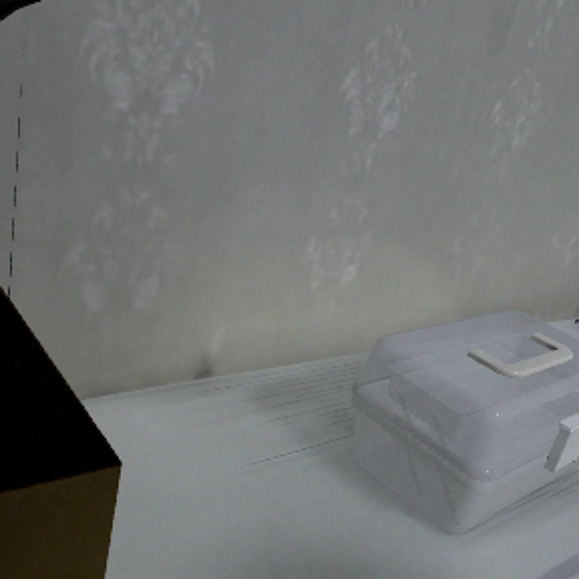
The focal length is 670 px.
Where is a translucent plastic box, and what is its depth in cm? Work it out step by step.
Pixel: (515, 384)
Edge pixels: (391, 333), (562, 472)
Size in pixels = sqrt((562 - 391)**2 + (472 - 333)**2) = 220 px
Actual size ~ 19.2 cm
Distance = focal length * actual size / size in pixels = 670 * 19.2 / 220 = 58.5 cm
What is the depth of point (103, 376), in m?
0.62
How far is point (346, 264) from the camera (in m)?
0.78
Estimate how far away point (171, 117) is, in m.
0.56
